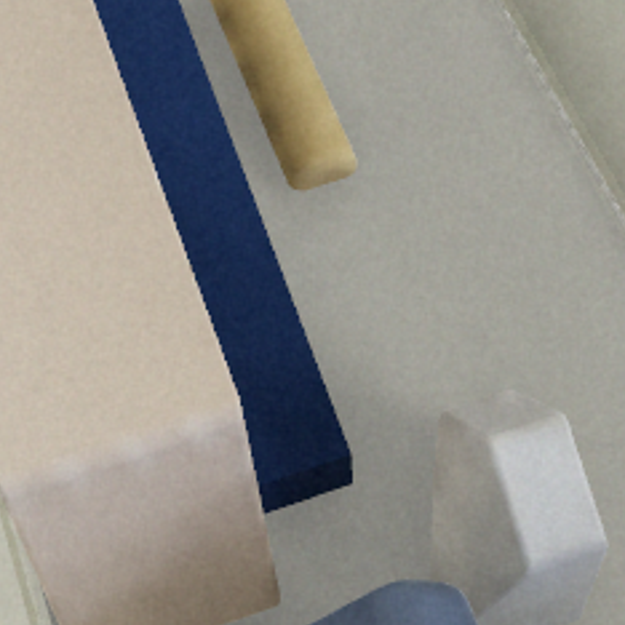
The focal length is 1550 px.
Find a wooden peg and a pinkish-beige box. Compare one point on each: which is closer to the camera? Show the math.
Wooden peg: pixel (252, 1), depth ≈ 39.6 cm
Pinkish-beige box: pixel (86, 377), depth ≈ 27.6 cm
Depths: 27.6 < 39.6
Closer to the camera: pinkish-beige box
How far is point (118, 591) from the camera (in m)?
0.301
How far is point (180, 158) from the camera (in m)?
0.355
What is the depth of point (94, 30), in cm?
31.2
